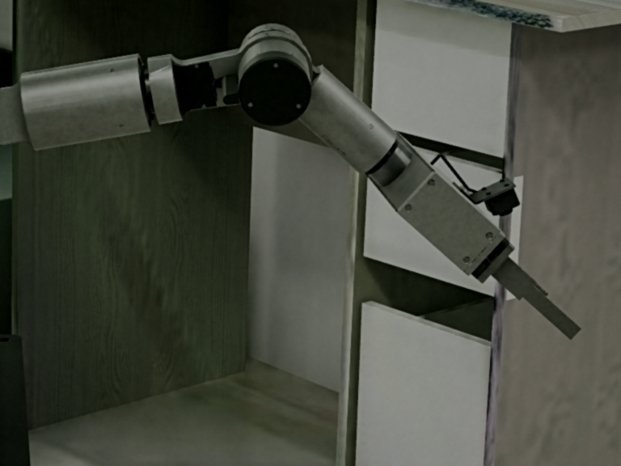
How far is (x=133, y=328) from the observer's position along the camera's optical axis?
122.54 inches

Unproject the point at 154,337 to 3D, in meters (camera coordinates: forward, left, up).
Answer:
(3.146, 0.222, -0.150)

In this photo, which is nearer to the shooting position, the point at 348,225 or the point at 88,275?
the point at 348,225

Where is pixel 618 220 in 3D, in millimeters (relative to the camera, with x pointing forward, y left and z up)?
(2425, -340, 14)

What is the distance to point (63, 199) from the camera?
297.1 centimetres

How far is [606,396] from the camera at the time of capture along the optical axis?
2.484m

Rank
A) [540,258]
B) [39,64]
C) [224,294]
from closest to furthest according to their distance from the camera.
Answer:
[540,258] → [39,64] → [224,294]

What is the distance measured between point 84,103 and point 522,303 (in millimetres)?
817

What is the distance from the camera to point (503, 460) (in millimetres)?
2378

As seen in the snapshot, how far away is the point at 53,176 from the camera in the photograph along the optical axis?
295.0cm

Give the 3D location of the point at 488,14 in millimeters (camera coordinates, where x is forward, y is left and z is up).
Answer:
(2212, -179, 220)

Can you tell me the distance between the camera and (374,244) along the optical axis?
8.032 feet

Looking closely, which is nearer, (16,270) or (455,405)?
(455,405)

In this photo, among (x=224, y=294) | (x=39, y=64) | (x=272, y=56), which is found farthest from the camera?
(x=224, y=294)

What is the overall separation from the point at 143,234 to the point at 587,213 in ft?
2.899

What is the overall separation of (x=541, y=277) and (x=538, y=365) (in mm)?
100

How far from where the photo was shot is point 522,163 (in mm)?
2287

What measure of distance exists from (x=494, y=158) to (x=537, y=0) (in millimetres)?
352

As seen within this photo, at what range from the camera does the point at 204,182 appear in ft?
10.322

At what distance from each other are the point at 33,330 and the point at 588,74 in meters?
0.984

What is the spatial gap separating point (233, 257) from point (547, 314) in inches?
59.77

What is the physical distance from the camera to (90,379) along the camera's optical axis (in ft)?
10.101

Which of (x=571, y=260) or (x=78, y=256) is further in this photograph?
(x=78, y=256)
